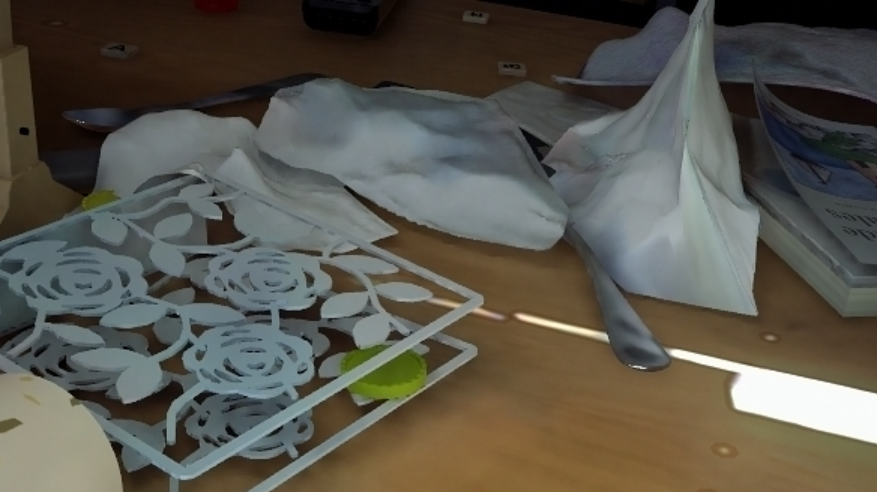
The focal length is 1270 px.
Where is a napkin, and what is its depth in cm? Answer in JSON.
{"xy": [335, 122], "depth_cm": 63.9}
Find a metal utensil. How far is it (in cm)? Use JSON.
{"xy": [641, 351], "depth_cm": 52.9}
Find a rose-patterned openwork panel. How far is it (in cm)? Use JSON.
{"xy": [78, 260], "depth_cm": 47.3}
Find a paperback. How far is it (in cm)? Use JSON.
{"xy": [873, 225], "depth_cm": 61.5}
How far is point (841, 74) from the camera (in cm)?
74.3
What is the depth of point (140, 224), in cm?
53.2
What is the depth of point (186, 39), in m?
0.856
